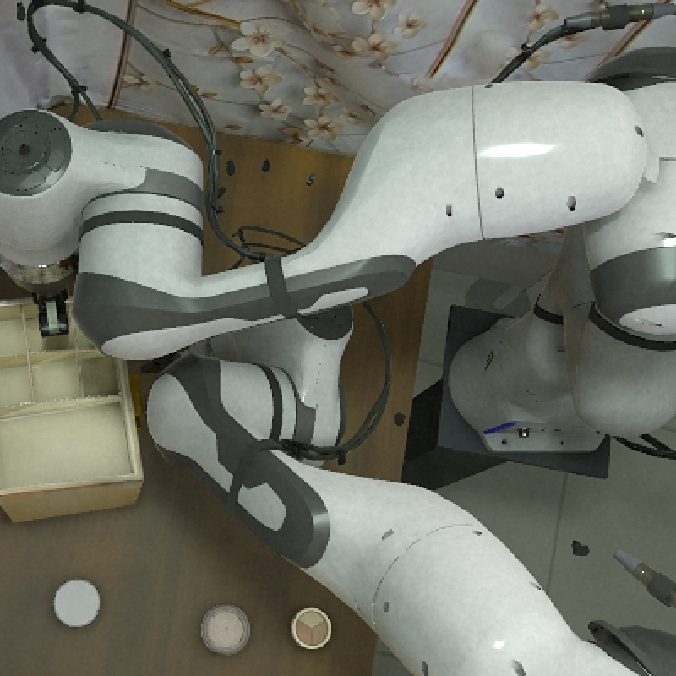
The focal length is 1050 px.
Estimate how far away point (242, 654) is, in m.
1.296
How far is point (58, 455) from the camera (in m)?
1.111
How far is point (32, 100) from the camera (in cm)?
140.8
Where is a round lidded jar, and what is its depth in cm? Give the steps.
Position in the image: (217, 626)
Opposite edges: (225, 605), (225, 654)
Span in the image = 654 − 605 = 49 px
Real span ≈ 5.8 cm
Distance = focal length × real span / span in the image = 1050 × 5.8 / 49 = 124.3 cm
